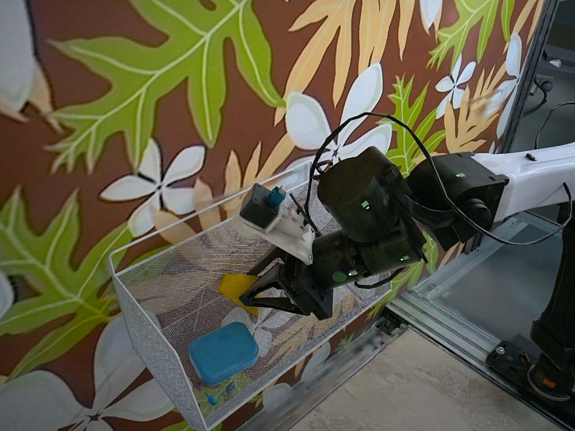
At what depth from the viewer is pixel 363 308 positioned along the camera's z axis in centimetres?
55.7

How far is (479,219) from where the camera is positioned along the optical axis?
465 millimetres

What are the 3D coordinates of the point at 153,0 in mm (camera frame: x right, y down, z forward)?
(-103, -165, 384)

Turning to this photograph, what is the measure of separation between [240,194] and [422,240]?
198 millimetres

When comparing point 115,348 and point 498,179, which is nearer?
point 498,179

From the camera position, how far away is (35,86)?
1.165ft

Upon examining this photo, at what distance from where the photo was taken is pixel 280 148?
554 millimetres

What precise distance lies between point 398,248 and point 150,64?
27.6 centimetres

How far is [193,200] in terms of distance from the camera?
503 mm

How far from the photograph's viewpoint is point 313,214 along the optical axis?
63.2 centimetres

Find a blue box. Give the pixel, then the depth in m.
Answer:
[207,356], 0.516 m

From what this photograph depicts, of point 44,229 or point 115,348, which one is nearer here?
point 44,229

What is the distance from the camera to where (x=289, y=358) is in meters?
0.532

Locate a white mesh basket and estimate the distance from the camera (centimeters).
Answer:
(132, 313), 47.7 centimeters

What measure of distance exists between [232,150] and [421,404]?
1.804 feet

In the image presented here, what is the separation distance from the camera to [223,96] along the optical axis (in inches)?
18.45

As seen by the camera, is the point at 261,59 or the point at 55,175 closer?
the point at 55,175

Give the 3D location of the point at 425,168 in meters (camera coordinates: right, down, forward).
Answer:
(0.139, -0.047, 0.501)

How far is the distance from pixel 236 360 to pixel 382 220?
21.0 cm
